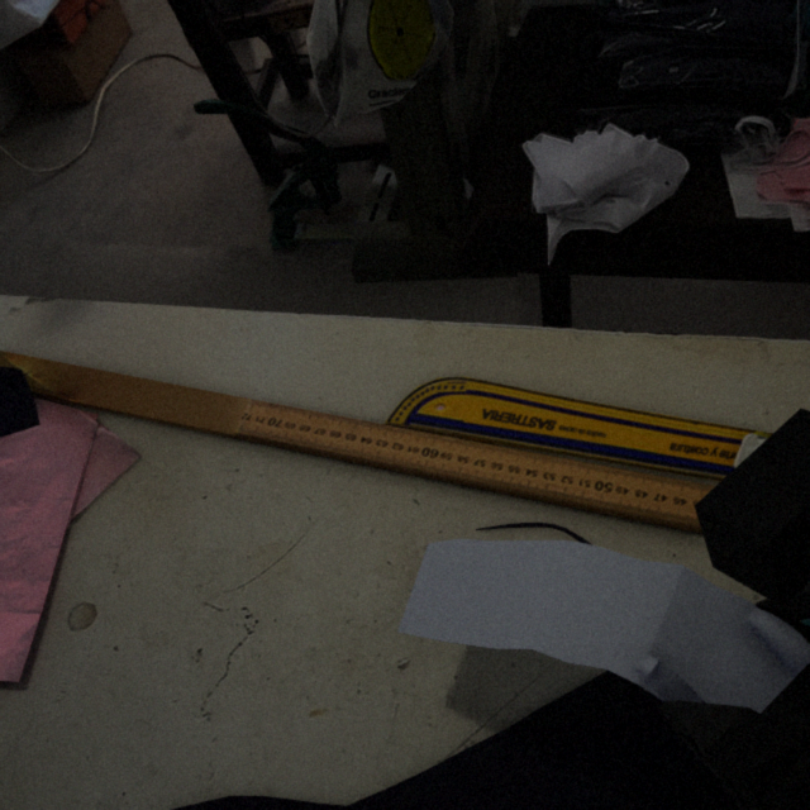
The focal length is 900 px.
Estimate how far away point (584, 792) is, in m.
0.414
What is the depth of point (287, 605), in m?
0.496
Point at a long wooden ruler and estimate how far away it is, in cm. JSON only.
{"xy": [263, 418], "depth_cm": 56.5}
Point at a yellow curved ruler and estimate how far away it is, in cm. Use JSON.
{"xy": [697, 449], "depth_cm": 50.2}
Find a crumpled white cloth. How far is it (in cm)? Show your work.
Position in the image: (642, 171)
Endpoints: (531, 204), (665, 144)
Apparent span = sqrt((665 - 531)^2 + (204 - 144)^2) = 147 px
Actual span: about 21.7 cm
Depth = focal length * actual span / apparent span = 900 * 21.7 / 147 = 132.9 cm
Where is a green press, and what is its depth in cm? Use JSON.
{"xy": [329, 218], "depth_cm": 207.3}
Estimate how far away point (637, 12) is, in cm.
138.4
